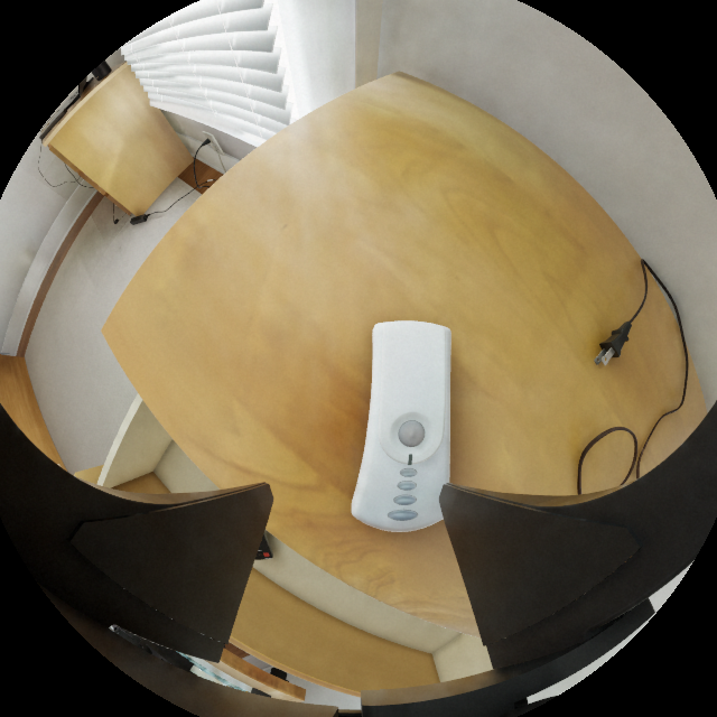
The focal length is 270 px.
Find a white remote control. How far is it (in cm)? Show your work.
Position in the image: (418, 404)
Opposite edges: (368, 422), (450, 432)
Span in the image = √((450 - 368)² + (432 - 422)²) = 83 px
True span ≈ 4.6 cm
Distance from the camera = focal length × true span / span in the image = 270 × 4.6 / 83 = 15.0 cm
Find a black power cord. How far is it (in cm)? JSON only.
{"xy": [616, 345], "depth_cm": 15.8}
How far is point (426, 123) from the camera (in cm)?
20.0
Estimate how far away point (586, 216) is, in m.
0.19
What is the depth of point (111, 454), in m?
0.24
